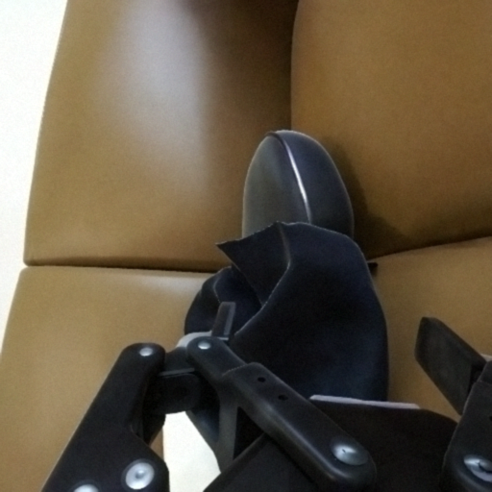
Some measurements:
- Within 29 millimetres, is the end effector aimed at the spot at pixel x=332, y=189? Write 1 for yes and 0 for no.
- 0
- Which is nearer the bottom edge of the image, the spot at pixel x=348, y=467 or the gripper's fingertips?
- The spot at pixel x=348, y=467.
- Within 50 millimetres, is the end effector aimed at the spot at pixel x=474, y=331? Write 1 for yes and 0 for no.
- 0
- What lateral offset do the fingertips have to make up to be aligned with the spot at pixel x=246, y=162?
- 63 millimetres left.
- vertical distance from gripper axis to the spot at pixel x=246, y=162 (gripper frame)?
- 81 millimetres up.
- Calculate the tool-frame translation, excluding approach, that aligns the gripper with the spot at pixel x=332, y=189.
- 28 millimetres right; 55 millimetres up.
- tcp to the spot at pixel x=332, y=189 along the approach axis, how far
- 131 millimetres.
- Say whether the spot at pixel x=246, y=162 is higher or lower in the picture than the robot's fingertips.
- Higher.
